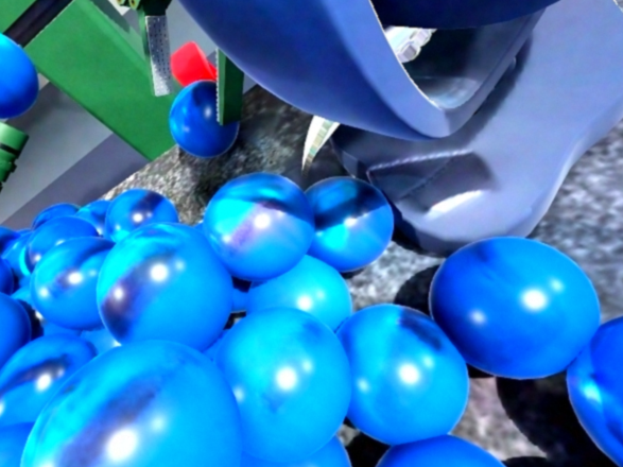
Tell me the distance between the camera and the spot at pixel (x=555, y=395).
About 0.166m
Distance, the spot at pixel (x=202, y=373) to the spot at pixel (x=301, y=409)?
About 0.039m
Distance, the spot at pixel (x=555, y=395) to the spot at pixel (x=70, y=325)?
About 0.267m
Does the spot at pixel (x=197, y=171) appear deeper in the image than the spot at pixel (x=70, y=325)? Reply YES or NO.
YES
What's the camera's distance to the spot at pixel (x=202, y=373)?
About 0.109m
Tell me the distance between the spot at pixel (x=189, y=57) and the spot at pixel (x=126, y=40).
About 0.736m
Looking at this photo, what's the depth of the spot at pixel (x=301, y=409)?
About 0.122m
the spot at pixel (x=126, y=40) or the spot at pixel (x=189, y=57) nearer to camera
The spot at pixel (x=126, y=40)
